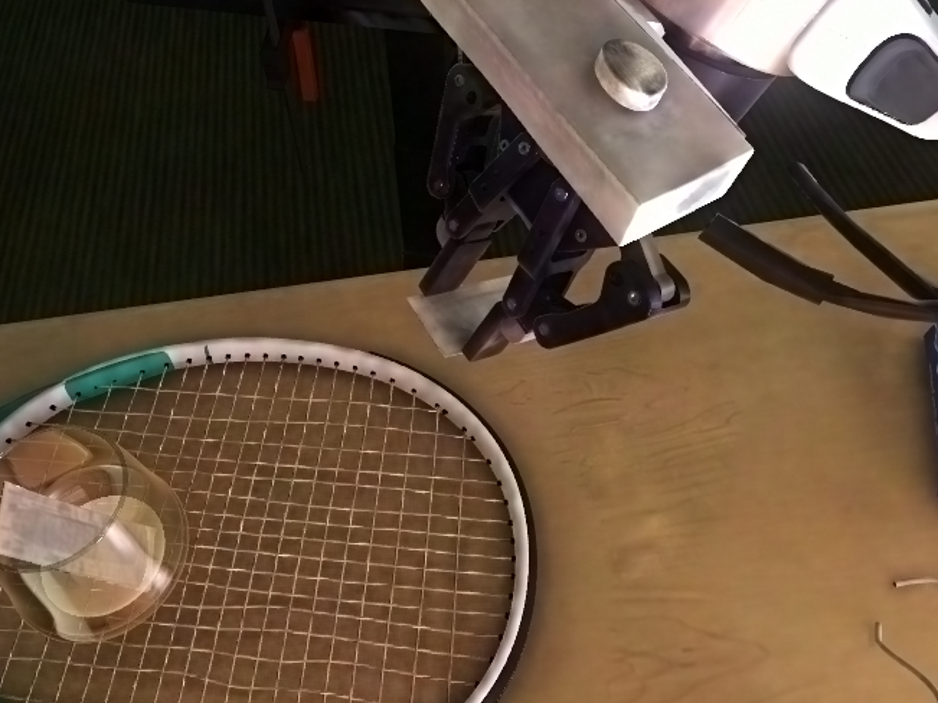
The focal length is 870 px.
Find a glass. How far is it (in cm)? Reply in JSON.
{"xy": [118, 484], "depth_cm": 50.1}
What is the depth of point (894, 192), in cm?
165.6
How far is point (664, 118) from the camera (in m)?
0.21
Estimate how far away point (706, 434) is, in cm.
53.7
